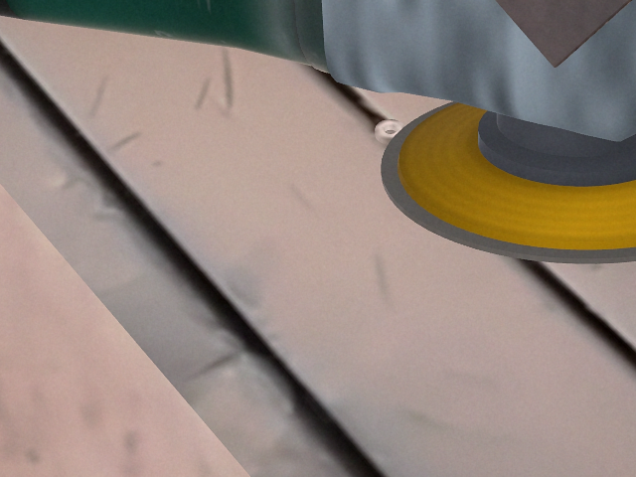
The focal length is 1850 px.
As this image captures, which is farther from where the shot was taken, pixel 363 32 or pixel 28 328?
pixel 363 32

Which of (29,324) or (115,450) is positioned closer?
(115,450)

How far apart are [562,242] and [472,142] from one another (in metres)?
0.054

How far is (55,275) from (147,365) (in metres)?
0.033

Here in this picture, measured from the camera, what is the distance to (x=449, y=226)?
47.3 cm

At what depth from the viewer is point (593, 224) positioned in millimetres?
464

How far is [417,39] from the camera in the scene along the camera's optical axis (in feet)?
1.564

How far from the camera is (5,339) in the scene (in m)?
0.380

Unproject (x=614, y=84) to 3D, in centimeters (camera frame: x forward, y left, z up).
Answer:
(45.8, -7.4, 3.8)

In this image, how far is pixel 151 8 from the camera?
528mm

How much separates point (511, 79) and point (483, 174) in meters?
0.029

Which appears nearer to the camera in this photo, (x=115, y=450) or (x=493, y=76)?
(x=115, y=450)

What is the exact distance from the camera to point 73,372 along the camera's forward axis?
374 millimetres

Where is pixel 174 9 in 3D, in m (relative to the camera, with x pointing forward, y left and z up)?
(0.524, 0.041, 0.065)

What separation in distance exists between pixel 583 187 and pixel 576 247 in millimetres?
22

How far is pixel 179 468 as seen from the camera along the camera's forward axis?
356 mm

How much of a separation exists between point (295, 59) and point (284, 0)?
0.021 metres

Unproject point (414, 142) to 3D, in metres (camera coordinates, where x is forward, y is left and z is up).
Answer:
(0.511, -0.027, 0.027)

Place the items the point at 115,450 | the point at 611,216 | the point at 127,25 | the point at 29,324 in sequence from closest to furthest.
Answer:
1. the point at 115,450
2. the point at 29,324
3. the point at 611,216
4. the point at 127,25

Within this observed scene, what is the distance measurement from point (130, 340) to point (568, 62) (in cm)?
14.4

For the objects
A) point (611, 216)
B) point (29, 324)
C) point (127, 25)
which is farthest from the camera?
point (127, 25)

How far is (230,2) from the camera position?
0.512m

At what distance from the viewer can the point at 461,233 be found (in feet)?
1.540
